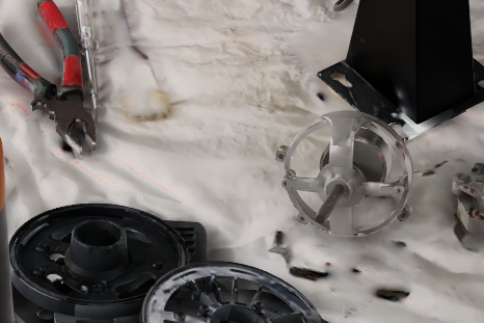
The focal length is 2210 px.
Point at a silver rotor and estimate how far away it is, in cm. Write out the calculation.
Position in the image: (355, 160)
Edges: (289, 200), (408, 148)
Apparent span = sqrt((408 - 289)^2 + (200 - 148)^2) = 130 px
Physical span ≈ 8.8 cm
Depth = focal length * physical span / apparent span = 2210 * 8.8 / 130 = 149.6 cm
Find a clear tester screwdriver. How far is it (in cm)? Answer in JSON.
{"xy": [92, 46], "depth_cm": 163.0}
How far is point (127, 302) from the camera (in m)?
1.405
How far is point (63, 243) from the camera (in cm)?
146.7
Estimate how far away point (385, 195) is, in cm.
146.1
